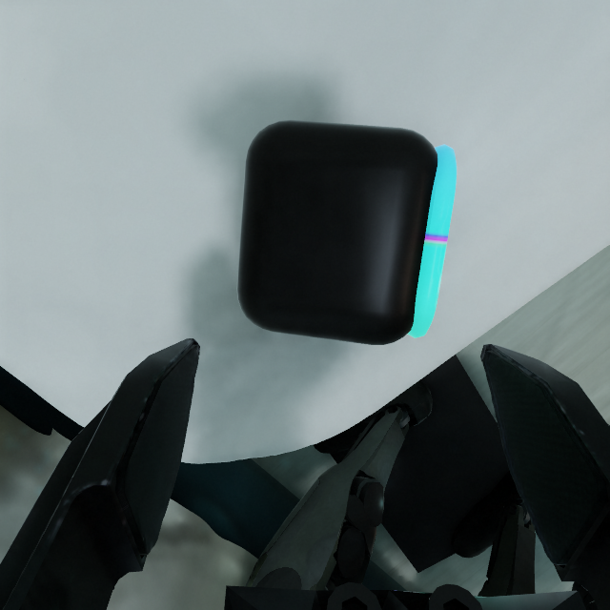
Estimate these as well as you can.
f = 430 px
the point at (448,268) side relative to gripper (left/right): right
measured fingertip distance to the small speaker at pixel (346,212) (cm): 5
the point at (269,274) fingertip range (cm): 4
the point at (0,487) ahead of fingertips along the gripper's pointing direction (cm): 13
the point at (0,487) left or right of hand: left
